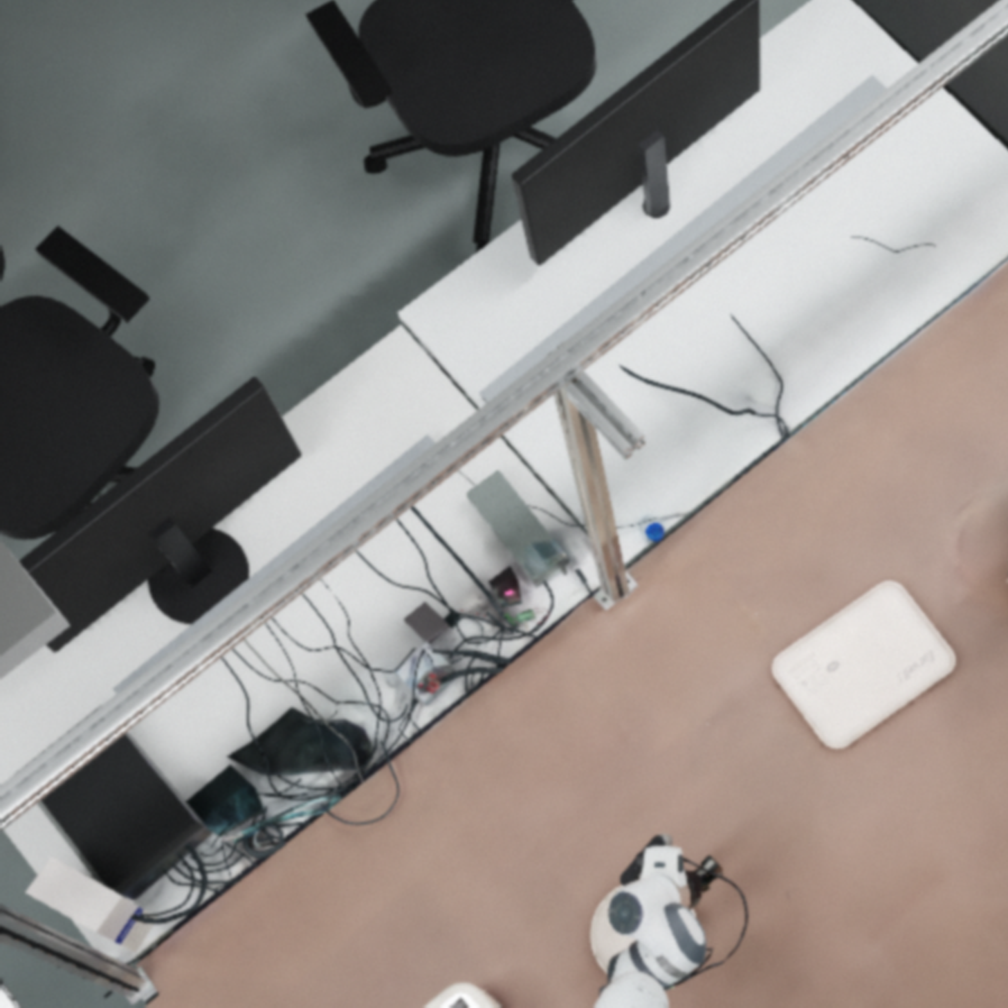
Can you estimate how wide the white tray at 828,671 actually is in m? 0.3 metres
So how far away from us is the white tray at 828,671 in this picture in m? 4.3 metres
